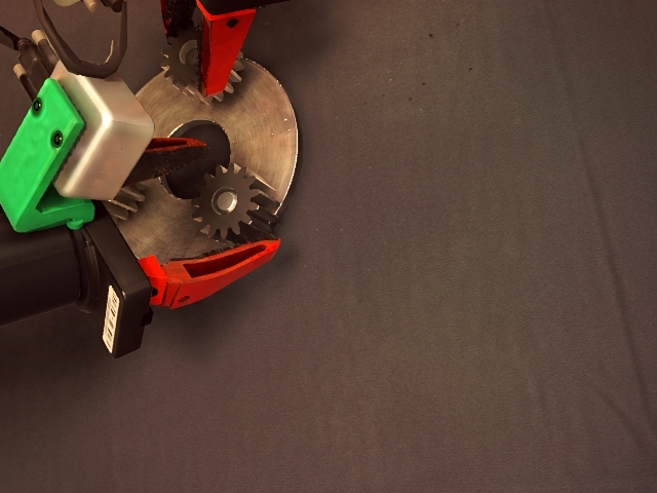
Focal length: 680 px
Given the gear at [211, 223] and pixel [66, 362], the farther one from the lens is pixel [66, 362].
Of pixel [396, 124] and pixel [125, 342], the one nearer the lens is pixel [125, 342].
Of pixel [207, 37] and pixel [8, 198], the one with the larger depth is pixel [207, 37].
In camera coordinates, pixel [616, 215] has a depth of 32 cm.
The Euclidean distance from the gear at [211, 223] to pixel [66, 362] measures 14 cm.
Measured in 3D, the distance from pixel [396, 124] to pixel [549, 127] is 8 cm.
